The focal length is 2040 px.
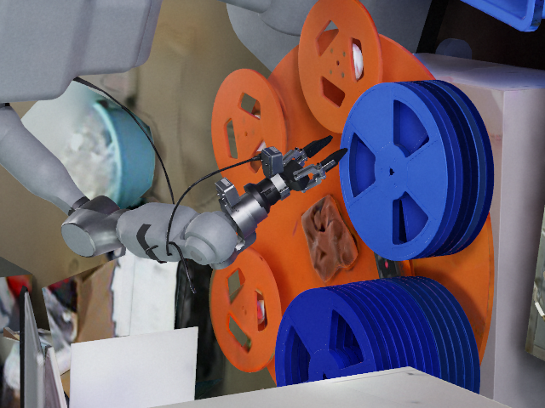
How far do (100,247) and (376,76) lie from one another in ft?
2.090

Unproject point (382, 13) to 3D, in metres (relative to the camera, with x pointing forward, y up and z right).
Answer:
(4.471, 0.420, 0.242)

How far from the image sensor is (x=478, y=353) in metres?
3.752

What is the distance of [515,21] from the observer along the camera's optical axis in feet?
12.119

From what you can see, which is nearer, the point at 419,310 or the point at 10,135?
the point at 419,310

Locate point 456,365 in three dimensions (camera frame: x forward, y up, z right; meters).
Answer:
(3.724, -0.295, 0.336)

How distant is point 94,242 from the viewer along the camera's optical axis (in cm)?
399.3

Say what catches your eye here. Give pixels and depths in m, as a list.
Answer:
- blue spool [319, 310]: 3.754 m
- orange disc [259, 298]: 4.405 m

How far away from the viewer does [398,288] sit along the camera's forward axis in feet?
12.423

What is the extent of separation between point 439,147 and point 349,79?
0.448 m

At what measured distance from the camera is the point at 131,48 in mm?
4183

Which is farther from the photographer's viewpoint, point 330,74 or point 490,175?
point 330,74

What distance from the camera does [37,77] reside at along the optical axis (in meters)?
4.075

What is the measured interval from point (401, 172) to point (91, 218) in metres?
0.658

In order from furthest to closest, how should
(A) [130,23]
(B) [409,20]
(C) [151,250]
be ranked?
(B) [409,20] → (A) [130,23] → (C) [151,250]

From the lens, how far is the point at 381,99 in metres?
3.755

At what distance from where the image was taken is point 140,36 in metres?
4.182

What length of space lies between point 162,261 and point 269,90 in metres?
0.488
